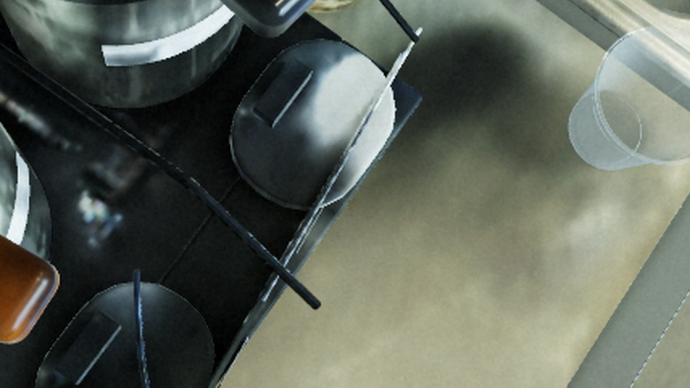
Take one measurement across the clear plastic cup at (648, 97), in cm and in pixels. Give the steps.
Real size ≈ 8.8 cm
Opposite edges: (642, 27), (654, 163)
Apparent size = √((654 - 642)² + (163 - 27)²) = 137 px
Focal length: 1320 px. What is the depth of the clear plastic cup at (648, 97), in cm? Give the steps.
Depth = focal length · real size / apparent size = 1320 · 8.8 / 137 = 84.8 cm
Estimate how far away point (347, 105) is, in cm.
83.1
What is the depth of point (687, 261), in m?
0.94
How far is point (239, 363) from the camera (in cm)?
86.3
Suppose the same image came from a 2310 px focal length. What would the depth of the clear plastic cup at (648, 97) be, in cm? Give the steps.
Depth = focal length · real size / apparent size = 2310 · 8.8 / 137 = 148.4 cm
